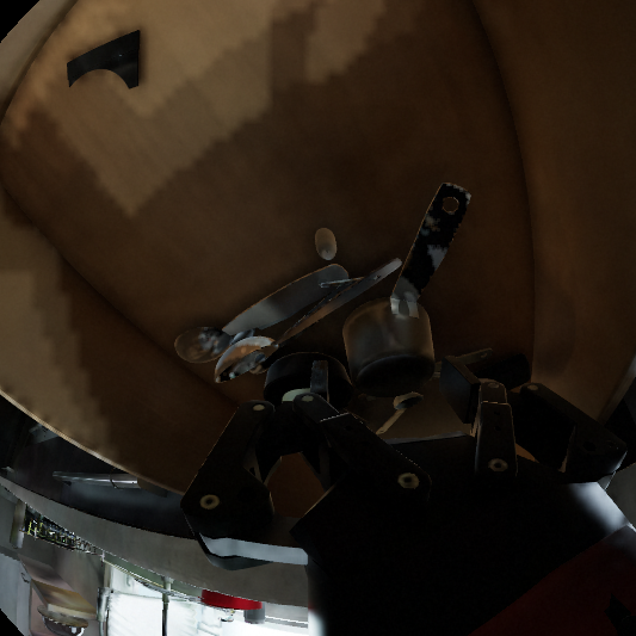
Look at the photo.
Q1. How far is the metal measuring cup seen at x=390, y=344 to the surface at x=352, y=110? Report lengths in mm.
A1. Approximately 108 mm

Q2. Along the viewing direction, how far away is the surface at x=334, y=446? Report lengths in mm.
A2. Approximately 85 mm

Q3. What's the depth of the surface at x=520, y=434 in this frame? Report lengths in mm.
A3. Approximately 110 mm

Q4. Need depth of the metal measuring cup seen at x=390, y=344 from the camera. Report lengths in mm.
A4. Approximately 148 mm

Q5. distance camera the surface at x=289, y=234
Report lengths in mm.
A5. Approximately 141 mm

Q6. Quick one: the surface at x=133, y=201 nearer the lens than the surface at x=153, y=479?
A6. Yes

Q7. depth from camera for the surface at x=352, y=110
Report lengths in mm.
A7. Approximately 100 mm

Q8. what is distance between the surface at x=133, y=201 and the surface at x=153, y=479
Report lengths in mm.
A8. Approximately 156 mm

